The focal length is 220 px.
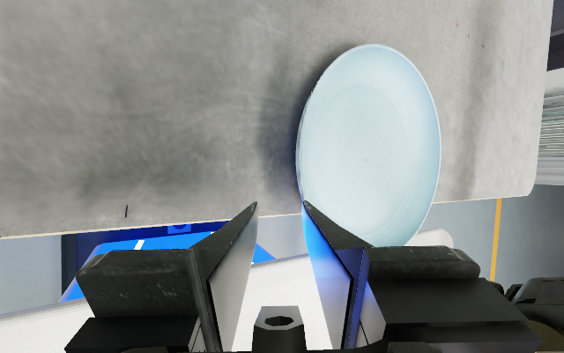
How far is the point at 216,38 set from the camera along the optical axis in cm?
14.9

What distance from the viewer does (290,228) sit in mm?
1091

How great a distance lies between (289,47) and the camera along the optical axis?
0.177m

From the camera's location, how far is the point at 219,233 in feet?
0.298

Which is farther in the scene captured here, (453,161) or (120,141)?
(453,161)

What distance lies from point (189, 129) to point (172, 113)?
14 millimetres

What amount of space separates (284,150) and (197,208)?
8.0cm

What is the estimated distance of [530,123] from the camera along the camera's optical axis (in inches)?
19.49

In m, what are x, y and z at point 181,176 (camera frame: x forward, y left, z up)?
(0.144, 0.066, 0.000)

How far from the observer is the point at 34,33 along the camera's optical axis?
107 millimetres

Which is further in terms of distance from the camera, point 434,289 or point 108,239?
point 108,239

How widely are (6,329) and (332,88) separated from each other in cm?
25.3

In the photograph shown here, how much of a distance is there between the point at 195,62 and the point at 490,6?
0.488 meters

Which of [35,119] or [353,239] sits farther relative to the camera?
[35,119]

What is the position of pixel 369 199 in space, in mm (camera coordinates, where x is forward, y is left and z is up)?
(232, -92, -25)

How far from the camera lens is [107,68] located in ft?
0.399

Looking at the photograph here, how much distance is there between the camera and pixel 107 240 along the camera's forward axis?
1.999ft

